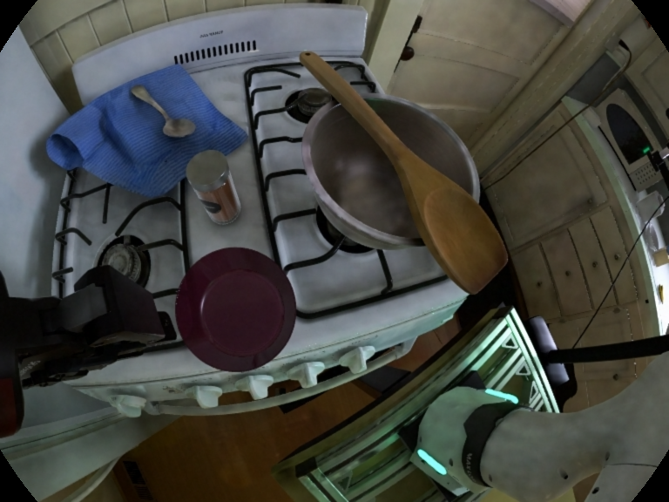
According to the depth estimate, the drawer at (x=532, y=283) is one hundred thirty-three centimetres from the camera.
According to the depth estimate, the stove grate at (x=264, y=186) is thirty-three centimetres from the camera.
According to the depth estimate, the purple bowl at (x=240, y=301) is twenty-eight centimetres from the camera.
